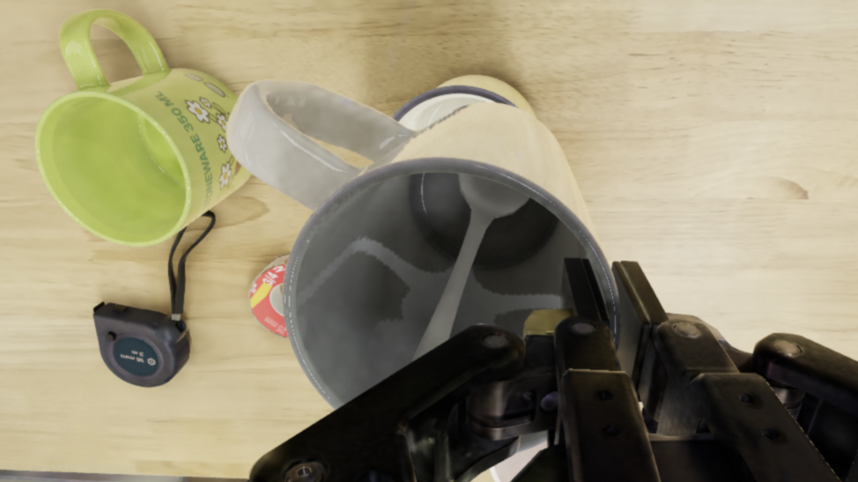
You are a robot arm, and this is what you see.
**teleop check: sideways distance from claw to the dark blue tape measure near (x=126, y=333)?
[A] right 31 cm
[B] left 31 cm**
[B] left 31 cm

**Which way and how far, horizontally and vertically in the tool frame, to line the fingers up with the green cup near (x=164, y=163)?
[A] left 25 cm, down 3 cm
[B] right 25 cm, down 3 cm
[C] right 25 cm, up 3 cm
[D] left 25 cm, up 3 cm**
[A] left 25 cm, down 3 cm

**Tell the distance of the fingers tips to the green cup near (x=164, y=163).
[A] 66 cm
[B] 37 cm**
[B] 37 cm

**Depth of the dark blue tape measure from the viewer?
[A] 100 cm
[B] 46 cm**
[B] 46 cm

